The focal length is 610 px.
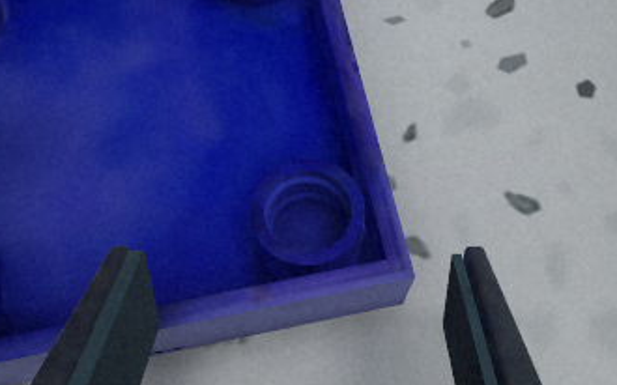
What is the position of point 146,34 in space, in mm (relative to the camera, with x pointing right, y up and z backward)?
(-60, 59, -232)

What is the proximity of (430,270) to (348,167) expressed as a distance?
44mm

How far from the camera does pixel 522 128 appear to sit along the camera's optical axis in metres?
0.218

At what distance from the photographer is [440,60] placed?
23.1 cm

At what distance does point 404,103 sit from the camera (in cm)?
22.4

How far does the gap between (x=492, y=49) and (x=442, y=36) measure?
0.065 feet

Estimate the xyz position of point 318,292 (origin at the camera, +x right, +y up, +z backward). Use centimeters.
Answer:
(0.3, -2.7, -16.4)

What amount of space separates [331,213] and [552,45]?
0.366 feet

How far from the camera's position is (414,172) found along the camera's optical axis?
0.696 feet

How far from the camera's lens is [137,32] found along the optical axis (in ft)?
0.762

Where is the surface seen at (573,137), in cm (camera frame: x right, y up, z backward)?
(9.5, 2.0, -21.6)

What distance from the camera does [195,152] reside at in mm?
211

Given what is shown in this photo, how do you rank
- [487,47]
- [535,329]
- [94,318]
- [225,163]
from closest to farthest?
[94,318] → [535,329] → [225,163] → [487,47]

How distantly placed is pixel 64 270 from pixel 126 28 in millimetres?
94

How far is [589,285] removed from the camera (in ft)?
0.636

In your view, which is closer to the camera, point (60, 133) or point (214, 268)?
point (214, 268)

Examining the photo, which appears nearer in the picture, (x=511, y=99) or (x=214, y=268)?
(x=214, y=268)

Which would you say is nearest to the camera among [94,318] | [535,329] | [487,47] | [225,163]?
[94,318]

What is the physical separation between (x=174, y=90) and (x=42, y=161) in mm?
51

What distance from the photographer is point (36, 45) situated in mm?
231

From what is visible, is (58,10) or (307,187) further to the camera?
(58,10)

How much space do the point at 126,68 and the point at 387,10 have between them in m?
0.102

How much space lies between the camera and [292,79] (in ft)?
0.727
